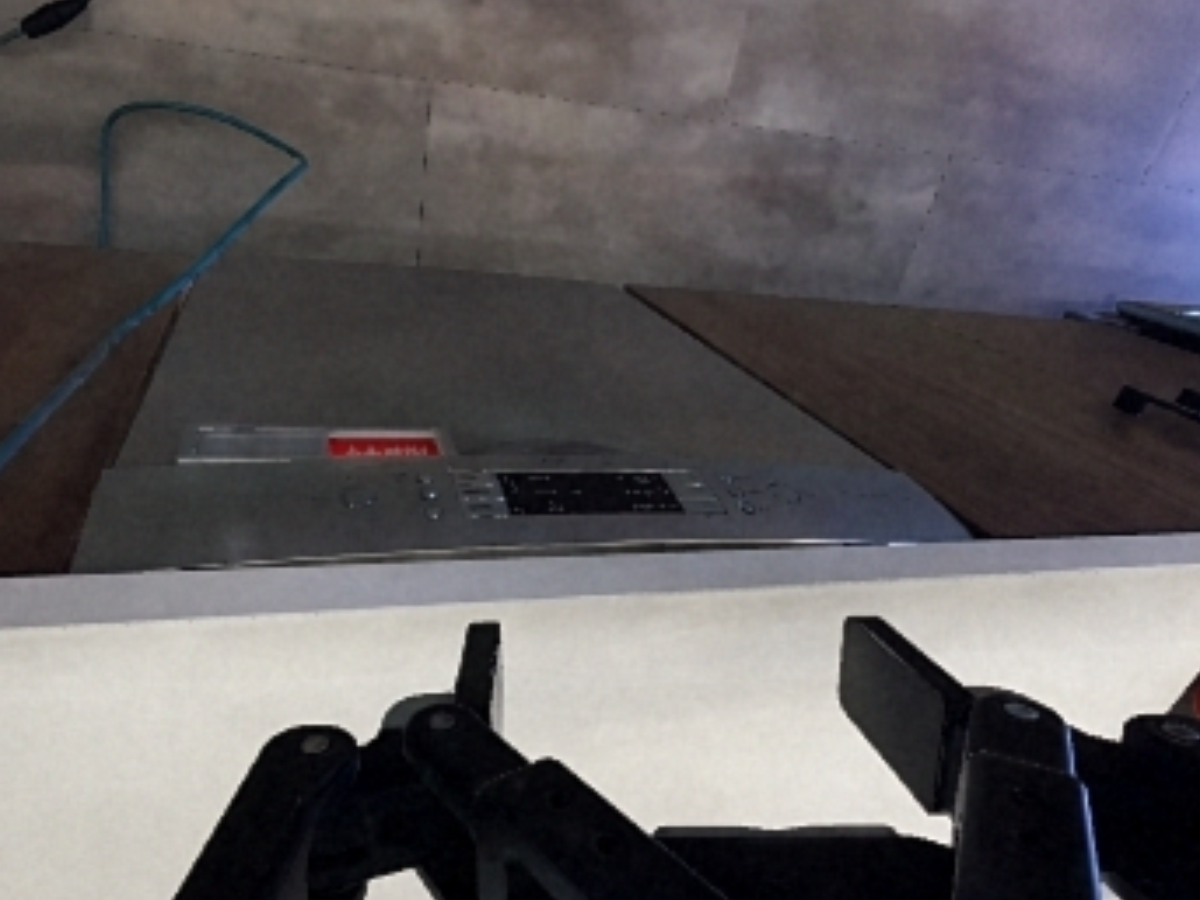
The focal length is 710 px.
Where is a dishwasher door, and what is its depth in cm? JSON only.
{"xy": [620, 467], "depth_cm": 49.2}
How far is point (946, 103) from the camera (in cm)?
119.2
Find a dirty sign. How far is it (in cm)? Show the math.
Location: (232, 442)
Endpoints: (178, 444), (454, 444)
Apparent span = 454 - 178 = 276 px
Real span ≈ 17.6 cm
Distance = focal length × real span / apparent span = 710 × 17.6 / 276 = 45.3 cm
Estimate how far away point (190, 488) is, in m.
0.412
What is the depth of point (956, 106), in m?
1.200
